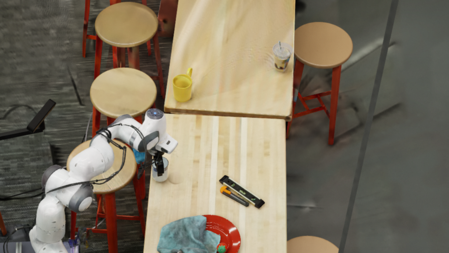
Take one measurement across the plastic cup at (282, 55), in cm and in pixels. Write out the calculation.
Physical size ≈ 14.1 cm
Endpoints: (282, 42), (282, 71)
Size in pixels = 71 - 42 = 29 px
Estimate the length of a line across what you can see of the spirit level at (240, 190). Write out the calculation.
Physical size ≈ 22.4 cm
Endpoints: (221, 177), (262, 205)
Size in pixels = sqrt((262 - 221)^2 + (205 - 177)^2) = 50 px
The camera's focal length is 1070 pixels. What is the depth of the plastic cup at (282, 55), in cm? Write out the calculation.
Distance from the camera = focal length * physical size / size in pixels = 1070 * 14.1 / 29 = 520.2 cm
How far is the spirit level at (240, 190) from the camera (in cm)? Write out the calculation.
Distance from the camera = focal length * physical size / size in pixels = 1070 * 22.4 / 50 = 479.4 cm
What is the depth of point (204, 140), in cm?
479.6
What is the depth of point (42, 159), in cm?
591.8
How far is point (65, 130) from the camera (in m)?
6.058
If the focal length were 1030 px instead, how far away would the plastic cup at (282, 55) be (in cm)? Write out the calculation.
Distance from the camera = focal length * physical size / size in pixels = 1030 * 14.1 / 29 = 500.8 cm
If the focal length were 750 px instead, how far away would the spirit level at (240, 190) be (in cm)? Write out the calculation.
Distance from the camera = focal length * physical size / size in pixels = 750 * 22.4 / 50 = 336.0 cm
